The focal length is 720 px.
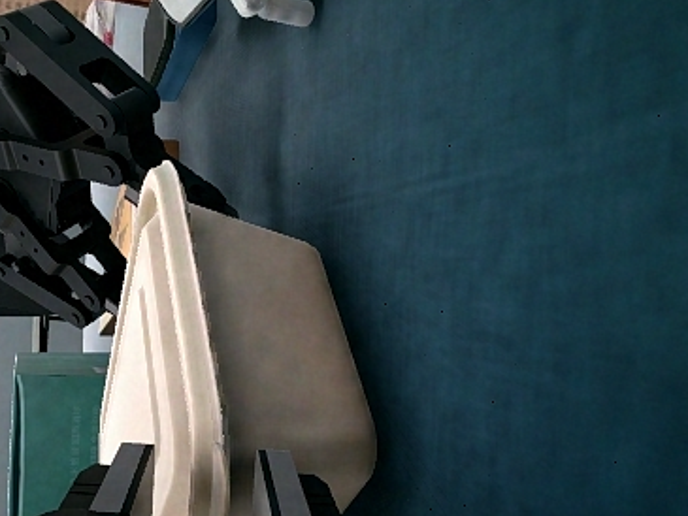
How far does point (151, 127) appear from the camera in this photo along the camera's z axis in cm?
25.4

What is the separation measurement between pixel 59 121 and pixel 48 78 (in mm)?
30

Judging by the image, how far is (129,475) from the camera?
0.413 feet

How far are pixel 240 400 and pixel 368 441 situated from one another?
0.122 ft

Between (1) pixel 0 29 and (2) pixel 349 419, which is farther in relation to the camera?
(1) pixel 0 29

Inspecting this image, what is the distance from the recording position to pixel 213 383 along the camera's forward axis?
0.507 feet

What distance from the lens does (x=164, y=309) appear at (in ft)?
0.618

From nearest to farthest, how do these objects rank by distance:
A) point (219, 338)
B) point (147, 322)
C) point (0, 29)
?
point (219, 338) < point (147, 322) < point (0, 29)

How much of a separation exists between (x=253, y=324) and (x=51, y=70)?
0.122 m

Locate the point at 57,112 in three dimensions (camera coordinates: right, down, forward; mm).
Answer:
(-112, -57, 272)

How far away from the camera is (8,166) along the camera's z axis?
0.873 ft

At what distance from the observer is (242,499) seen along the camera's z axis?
163 millimetres

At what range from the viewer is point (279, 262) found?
0.214 meters

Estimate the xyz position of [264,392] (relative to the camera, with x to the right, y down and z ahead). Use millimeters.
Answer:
(-20, 33, 176)

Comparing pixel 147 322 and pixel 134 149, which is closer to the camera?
pixel 147 322

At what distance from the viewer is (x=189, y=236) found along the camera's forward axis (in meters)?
0.183

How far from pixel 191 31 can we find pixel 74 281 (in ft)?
0.502

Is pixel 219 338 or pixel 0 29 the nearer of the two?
pixel 219 338

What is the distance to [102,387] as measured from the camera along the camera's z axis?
42.7cm

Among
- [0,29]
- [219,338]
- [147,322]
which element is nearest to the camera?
[219,338]

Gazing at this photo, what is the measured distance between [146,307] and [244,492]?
6.8cm

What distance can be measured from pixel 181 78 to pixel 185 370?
11.88 inches

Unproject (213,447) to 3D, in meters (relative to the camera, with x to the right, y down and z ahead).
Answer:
(-0.027, 0.040, 0.148)
